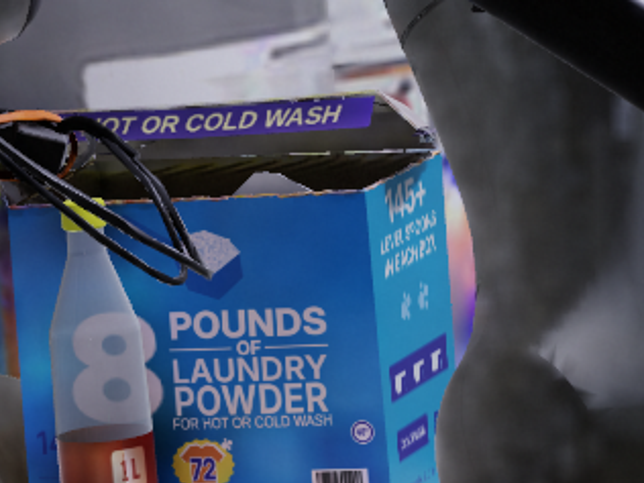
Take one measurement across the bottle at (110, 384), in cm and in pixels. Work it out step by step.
Physical size ≈ 6.7 cm
Endpoints: (53, 390), (146, 381)
Size in pixels = √((146 − 53)² + (390 − 381)²) = 93 px
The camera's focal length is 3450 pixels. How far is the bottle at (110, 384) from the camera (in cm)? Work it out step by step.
Distance = focal length × physical size / size in pixels = 3450 × 6.7 / 93 = 248.5 cm
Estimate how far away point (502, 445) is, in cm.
131.3
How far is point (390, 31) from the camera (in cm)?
302.1
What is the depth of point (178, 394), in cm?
250.6
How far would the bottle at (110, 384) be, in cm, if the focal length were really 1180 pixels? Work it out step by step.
Distance = focal length × physical size / size in pixels = 1180 × 6.7 / 93 = 85.0 cm
